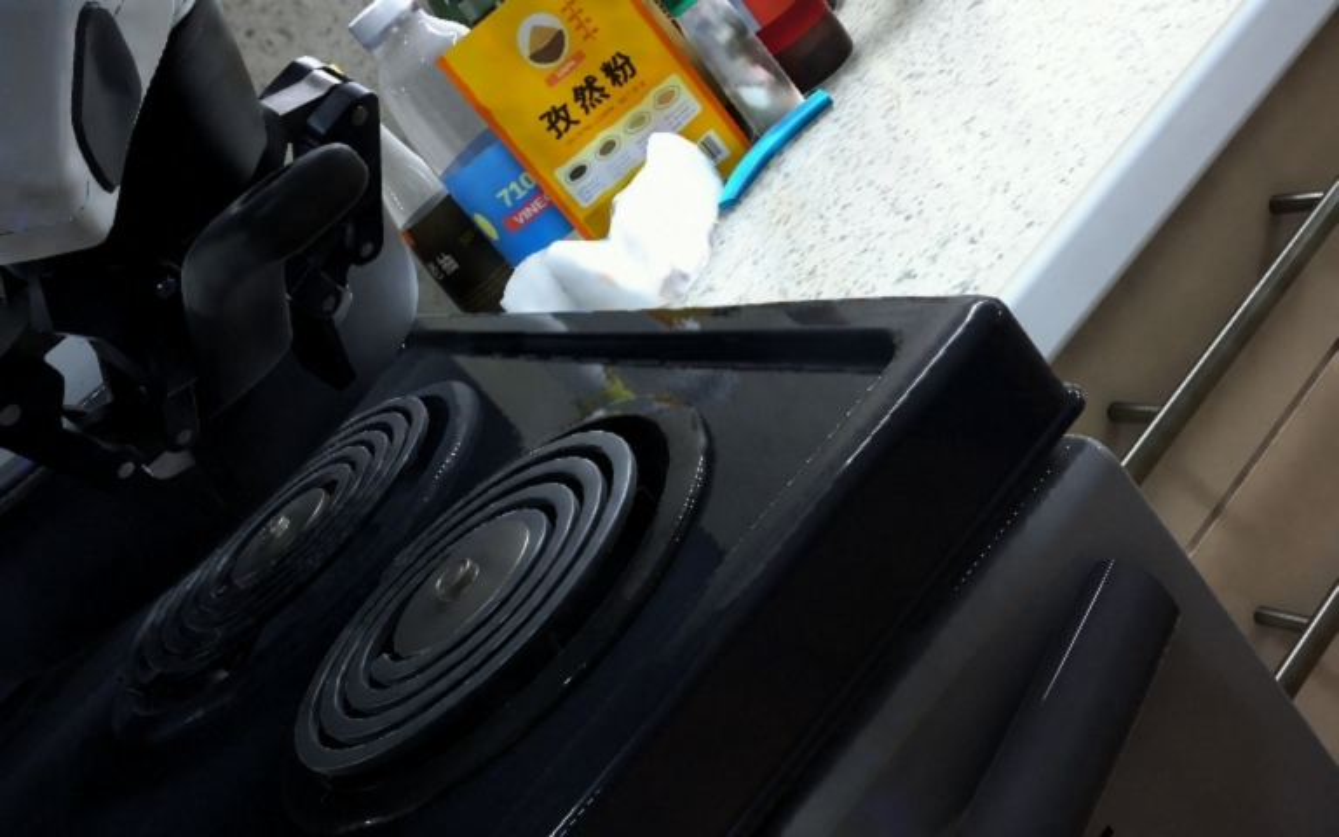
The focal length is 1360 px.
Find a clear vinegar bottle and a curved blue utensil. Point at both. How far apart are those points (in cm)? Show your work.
Clear vinegar bottle: pixel (494, 201), depth ≈ 83.7 cm
Curved blue utensil: pixel (757, 154), depth ≈ 81.0 cm
Gap in the image plane ≈ 16.2 cm
Depth gap = 83.7 − 81.0 = 2.7 cm
Straight-line distance = √(gap in the image plane² + depth gap²) = √(16.2² + 2.7²) = 16.4 cm
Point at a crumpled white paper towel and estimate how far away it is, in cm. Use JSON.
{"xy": [658, 253], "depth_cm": 74.5}
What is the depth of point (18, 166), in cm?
22.7
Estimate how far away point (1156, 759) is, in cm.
38.7
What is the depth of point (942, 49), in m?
0.76
